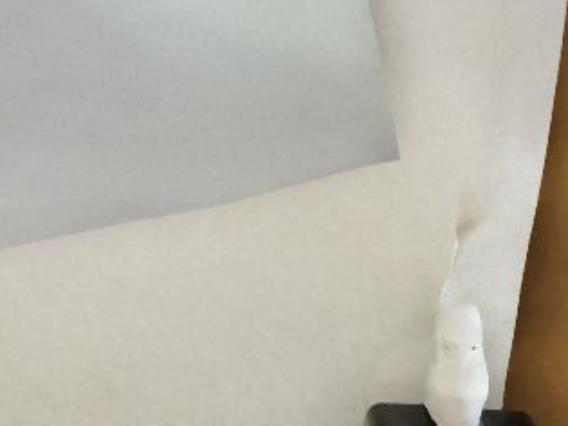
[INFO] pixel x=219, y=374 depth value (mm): 171
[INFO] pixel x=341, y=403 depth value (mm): 171
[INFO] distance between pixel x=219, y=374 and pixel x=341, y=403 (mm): 15
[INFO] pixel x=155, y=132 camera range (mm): 163
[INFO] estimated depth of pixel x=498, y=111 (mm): 167
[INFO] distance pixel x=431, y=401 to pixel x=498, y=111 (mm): 35
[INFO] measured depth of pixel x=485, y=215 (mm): 165
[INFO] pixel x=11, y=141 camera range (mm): 163
